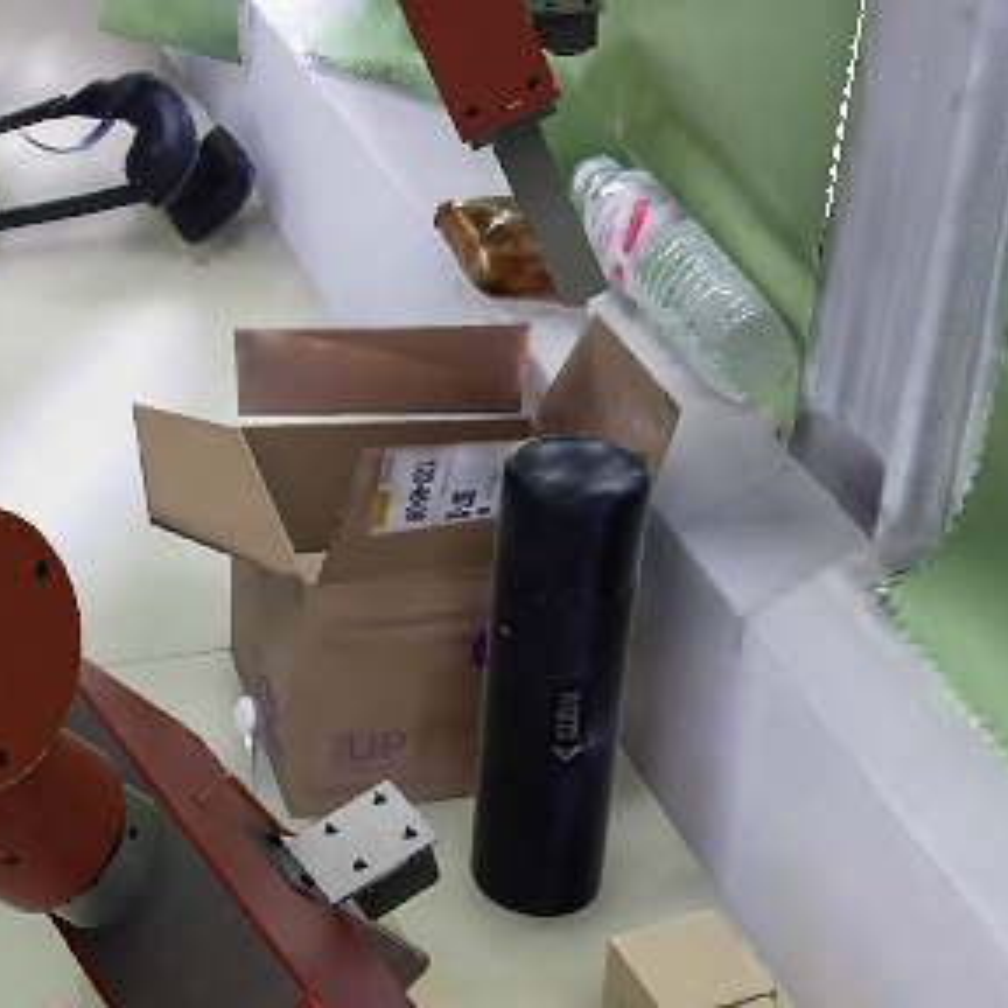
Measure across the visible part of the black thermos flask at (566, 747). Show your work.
Actual span ≈ 5.9 cm
Edge pixels: (480, 738), (615, 753)
Span in the image = √((615 − 480)² + (753 − 738)²) = 136 px
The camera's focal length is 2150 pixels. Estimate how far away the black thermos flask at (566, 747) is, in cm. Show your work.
Depth = focal length × actual span ÷ span in the image = 2150 × 5.9 ÷ 136 = 93.3 cm
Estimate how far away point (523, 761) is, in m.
0.922
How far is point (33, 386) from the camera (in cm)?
138.7
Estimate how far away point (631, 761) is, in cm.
106.5
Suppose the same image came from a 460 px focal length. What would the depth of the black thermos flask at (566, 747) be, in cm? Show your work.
Depth = focal length × actual span ÷ span in the image = 460 × 5.9 ÷ 136 = 20.0 cm
